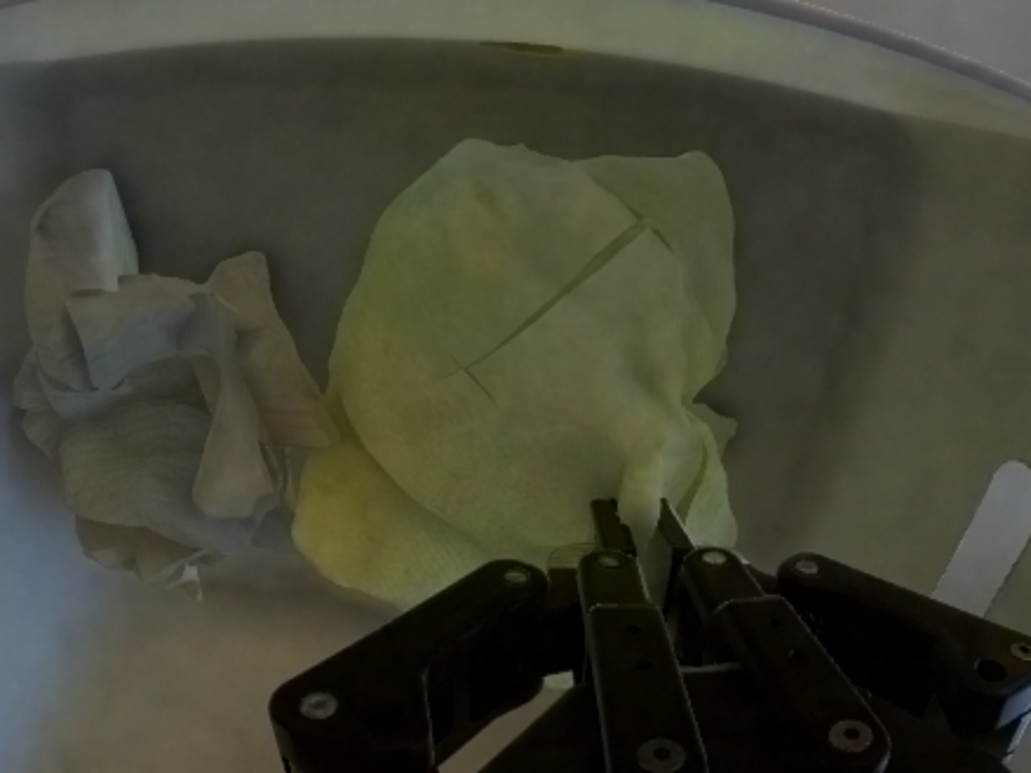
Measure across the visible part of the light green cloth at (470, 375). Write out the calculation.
Real size ≈ 11.4 cm
Edges: (328, 375), (716, 375)
Size in the image = 716 - 328 = 388 px
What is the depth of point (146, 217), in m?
0.230
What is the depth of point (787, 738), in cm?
7.4
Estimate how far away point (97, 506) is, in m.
0.198
